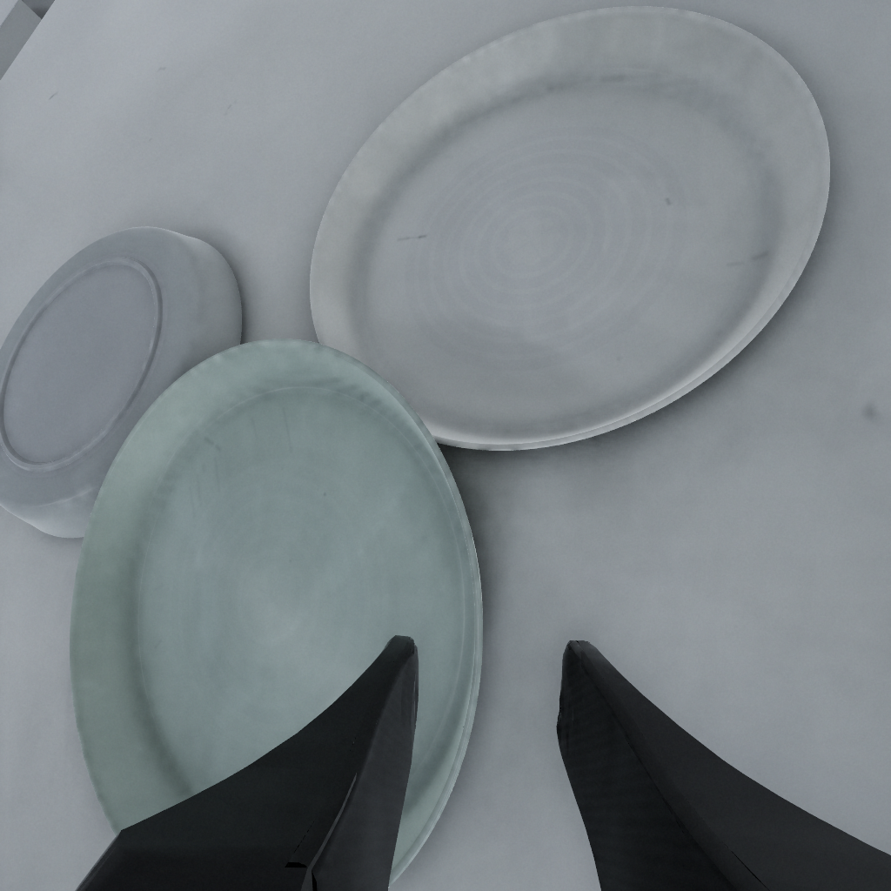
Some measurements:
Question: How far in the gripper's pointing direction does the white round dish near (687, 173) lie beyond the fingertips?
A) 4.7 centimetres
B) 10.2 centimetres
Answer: B

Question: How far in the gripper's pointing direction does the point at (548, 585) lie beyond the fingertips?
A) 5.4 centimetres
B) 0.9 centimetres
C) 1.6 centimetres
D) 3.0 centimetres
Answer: A

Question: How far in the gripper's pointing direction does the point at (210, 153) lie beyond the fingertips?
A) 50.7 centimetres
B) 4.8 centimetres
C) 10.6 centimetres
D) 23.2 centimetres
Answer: D

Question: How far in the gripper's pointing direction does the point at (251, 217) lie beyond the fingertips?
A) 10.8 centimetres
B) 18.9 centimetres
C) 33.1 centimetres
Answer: B

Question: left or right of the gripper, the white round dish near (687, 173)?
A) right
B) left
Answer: A

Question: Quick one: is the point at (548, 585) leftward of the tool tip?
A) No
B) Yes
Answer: A

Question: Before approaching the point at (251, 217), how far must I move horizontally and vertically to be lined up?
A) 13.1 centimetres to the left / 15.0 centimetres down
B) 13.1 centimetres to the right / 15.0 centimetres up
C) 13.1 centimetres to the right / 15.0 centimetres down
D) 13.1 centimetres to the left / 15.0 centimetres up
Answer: D

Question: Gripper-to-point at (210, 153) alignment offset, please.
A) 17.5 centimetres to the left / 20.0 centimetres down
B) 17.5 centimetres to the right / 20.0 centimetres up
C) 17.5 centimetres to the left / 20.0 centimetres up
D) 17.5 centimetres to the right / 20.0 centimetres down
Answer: C

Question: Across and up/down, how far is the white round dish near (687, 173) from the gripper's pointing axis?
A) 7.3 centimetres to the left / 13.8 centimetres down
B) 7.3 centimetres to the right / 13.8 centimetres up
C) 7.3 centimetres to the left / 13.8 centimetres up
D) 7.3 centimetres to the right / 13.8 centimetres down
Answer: B

